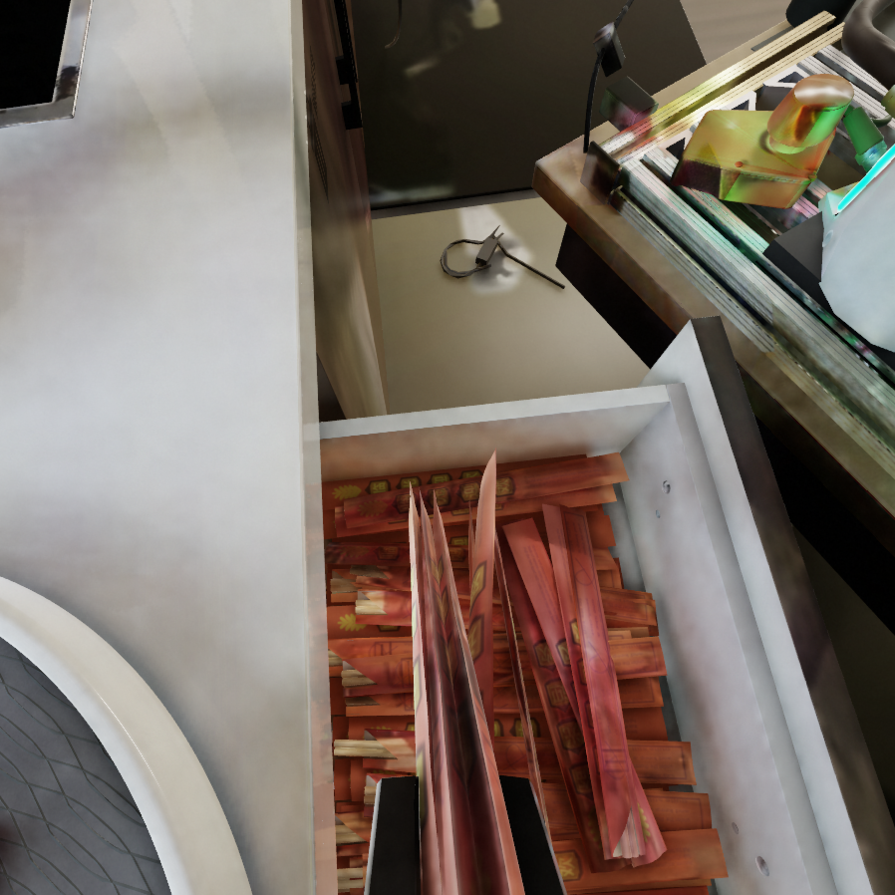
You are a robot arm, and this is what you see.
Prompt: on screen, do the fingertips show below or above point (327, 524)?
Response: below

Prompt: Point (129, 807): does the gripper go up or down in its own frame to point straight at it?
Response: down

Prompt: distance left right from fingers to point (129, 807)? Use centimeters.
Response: left 11.4 cm

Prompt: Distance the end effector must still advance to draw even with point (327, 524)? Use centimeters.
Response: about 29.2 cm

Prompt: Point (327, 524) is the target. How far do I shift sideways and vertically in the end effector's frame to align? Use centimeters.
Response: left 7.7 cm, then down 3.9 cm

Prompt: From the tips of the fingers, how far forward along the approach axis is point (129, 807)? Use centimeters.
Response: about 7.4 cm

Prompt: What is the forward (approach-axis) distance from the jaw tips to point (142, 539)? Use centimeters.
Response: about 15.1 cm

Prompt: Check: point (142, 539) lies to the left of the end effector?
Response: yes

